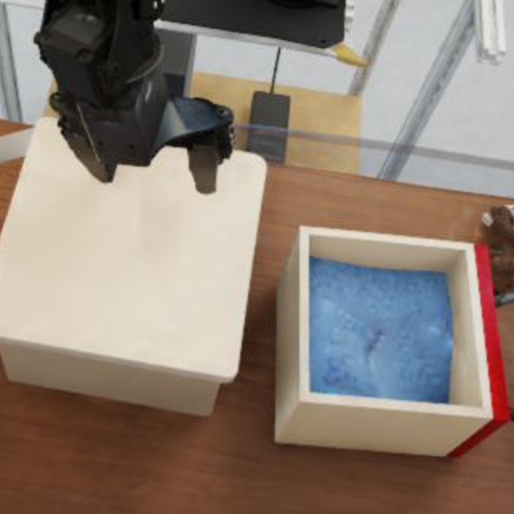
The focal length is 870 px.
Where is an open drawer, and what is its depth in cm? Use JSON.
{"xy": [469, 285], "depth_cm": 54.0}
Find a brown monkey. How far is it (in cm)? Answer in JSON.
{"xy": [513, 218], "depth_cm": 62.8}
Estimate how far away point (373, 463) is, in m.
0.565
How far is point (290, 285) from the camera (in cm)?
56.2
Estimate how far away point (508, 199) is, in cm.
68.0
